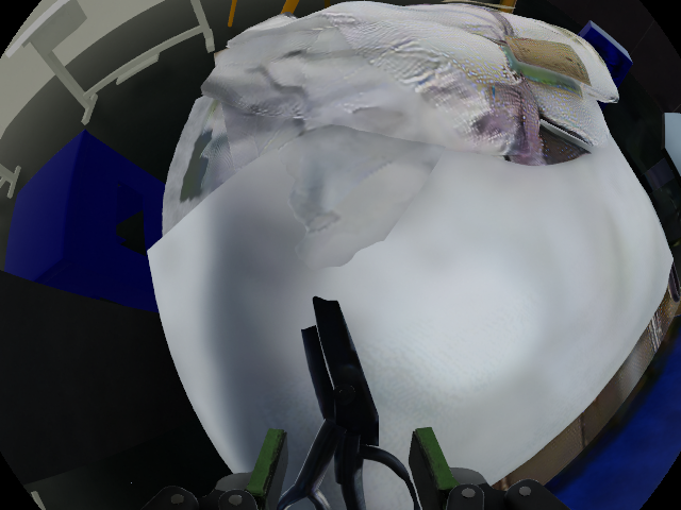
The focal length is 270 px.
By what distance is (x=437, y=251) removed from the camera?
14.8cm

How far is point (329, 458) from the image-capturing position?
0.117 m

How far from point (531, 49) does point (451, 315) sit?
0.722 ft

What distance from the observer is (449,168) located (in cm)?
17.0

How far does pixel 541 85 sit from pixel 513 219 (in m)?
0.137

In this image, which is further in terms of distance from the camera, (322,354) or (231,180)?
(231,180)

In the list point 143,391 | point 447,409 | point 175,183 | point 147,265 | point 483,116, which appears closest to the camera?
point 447,409

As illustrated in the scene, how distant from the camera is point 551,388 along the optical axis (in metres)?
0.121

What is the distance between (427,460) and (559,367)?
118mm

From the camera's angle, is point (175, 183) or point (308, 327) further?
point (175, 183)

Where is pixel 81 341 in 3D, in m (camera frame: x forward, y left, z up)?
(0.139, 0.209, -0.070)

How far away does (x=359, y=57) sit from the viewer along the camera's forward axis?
0.150m

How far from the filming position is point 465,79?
0.149 m

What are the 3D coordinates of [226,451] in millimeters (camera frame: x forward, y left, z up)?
(126, 71, -121)

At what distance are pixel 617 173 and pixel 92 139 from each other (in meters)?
0.827

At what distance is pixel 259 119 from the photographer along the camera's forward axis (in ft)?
0.646

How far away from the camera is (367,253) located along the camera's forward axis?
0.151 metres
